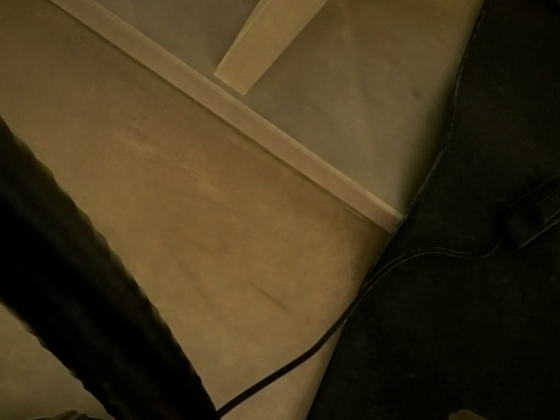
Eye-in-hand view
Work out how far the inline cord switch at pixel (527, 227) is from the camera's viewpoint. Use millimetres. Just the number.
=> 365
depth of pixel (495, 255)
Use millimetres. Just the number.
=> 363
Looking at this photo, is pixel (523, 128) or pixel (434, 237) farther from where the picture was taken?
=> pixel (523, 128)
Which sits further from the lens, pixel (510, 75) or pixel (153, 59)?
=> pixel (510, 75)
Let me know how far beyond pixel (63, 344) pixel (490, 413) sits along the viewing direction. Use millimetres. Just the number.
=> 305
